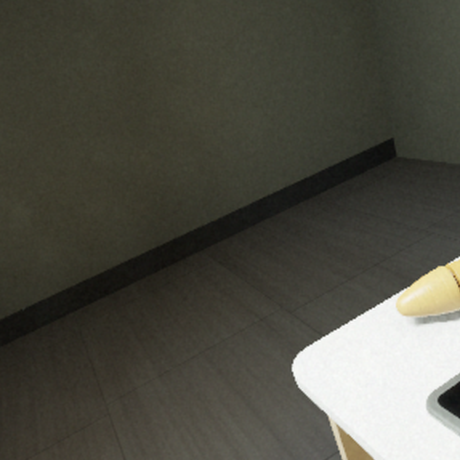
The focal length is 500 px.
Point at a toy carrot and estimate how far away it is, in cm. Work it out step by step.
Position in the image: (428, 289)
Opposite edges: (399, 313), (456, 284)
Size in pixels = √((456 - 399)² + (313 - 284)²) = 64 px
Physical size ≈ 4.8 cm
Distance = focal length × physical size / size in pixels = 500 × 4.8 / 64 = 37.5 cm
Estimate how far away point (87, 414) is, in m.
1.395
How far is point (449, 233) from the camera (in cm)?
169.9
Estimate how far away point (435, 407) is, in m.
0.311
